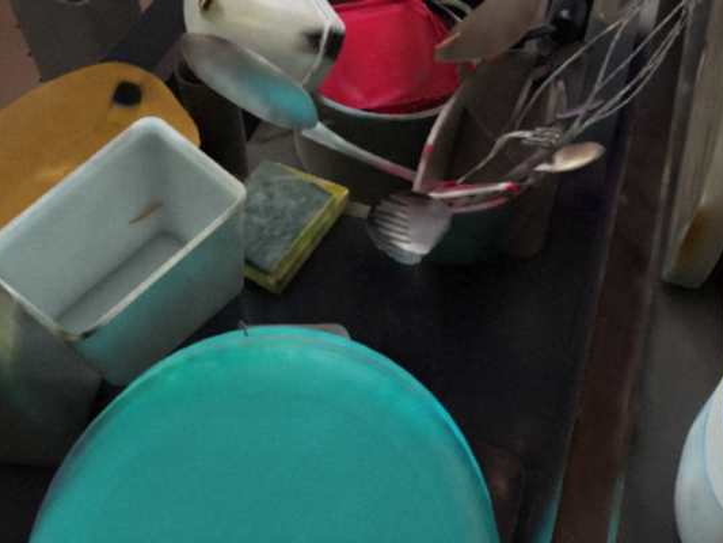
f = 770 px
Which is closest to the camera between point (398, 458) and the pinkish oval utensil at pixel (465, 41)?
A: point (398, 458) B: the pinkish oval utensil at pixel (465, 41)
A: point (398, 458)
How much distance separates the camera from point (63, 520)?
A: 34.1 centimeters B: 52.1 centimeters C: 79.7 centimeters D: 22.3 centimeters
A: 34.1 centimeters
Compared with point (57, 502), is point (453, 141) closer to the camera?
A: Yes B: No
B: No
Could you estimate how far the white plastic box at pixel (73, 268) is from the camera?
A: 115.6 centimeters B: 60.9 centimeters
B: 60.9 centimeters
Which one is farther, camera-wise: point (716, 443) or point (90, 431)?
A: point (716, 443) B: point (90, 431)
B: point (90, 431)
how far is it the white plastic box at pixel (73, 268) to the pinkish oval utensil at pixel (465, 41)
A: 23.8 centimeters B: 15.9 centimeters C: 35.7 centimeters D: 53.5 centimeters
C: 35.7 centimeters
